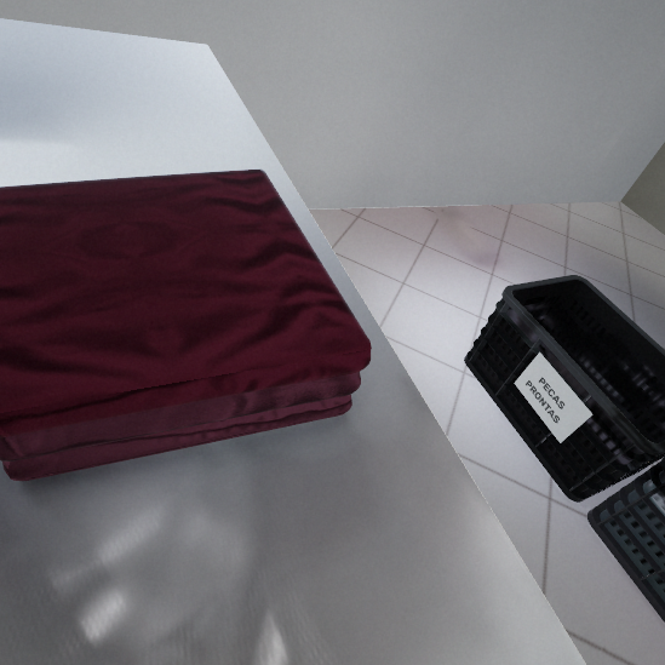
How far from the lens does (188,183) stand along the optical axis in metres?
0.263

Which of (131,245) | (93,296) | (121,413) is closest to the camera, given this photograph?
(121,413)

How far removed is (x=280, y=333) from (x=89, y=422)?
80 mm

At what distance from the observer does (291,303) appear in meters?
0.204

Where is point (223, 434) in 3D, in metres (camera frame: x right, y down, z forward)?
(-0.049, 0.046, 0.201)

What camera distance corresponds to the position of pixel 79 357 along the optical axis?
0.164 meters

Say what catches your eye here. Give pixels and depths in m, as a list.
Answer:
- dark red folded garment (126, 327): 0.177 m

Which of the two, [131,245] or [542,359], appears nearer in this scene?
[131,245]

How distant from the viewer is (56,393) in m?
0.154

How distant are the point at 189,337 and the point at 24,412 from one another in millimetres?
60

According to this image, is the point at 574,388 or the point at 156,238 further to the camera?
the point at 574,388

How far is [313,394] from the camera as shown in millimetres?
203

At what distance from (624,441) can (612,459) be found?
53 mm

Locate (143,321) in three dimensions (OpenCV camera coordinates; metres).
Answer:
(-0.076, -0.004, 0.181)

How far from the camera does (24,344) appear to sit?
6.49 inches

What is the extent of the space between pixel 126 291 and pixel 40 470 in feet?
0.256

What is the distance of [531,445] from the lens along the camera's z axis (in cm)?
123.8

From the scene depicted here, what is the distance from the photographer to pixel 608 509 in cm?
106.2
